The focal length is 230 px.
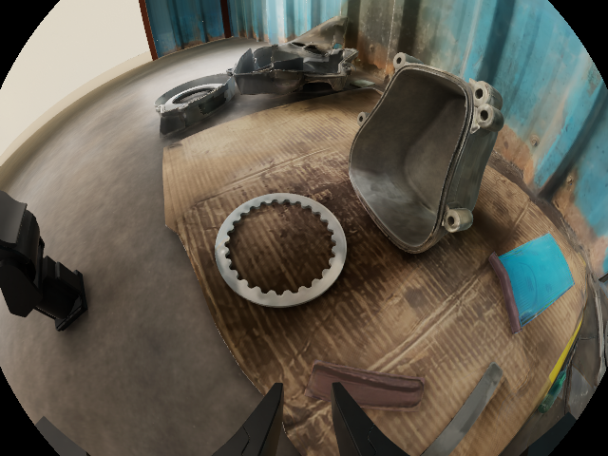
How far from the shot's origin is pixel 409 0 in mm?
297

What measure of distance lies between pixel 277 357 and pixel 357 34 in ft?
2.618

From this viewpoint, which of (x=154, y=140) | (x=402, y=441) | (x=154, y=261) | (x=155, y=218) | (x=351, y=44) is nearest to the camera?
(x=402, y=441)

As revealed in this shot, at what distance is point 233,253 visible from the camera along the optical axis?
0.703 ft

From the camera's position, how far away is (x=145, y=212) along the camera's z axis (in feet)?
0.864

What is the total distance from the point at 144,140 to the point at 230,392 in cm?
48.8

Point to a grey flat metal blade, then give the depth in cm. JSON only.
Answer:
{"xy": [460, 430], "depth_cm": 10.6}

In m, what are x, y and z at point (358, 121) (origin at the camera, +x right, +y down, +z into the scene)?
(0.063, -0.123, 0.241)

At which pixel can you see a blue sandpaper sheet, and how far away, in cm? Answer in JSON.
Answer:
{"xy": [524, 268], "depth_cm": 18.2}

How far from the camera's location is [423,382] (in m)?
0.139

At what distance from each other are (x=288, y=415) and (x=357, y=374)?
0.061 metres

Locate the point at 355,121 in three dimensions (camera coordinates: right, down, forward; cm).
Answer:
(9.0, -18.6, 36.4)

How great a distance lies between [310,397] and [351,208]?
192 millimetres

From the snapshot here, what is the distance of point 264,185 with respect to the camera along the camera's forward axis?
269 millimetres

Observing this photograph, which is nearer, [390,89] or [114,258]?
[390,89]

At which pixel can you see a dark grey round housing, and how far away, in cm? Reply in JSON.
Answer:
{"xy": [203, 106], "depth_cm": 38.6}

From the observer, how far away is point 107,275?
0.206 metres

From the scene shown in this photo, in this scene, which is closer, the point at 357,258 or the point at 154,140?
the point at 357,258

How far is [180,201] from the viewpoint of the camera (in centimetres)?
25.6

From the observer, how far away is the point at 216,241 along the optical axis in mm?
214
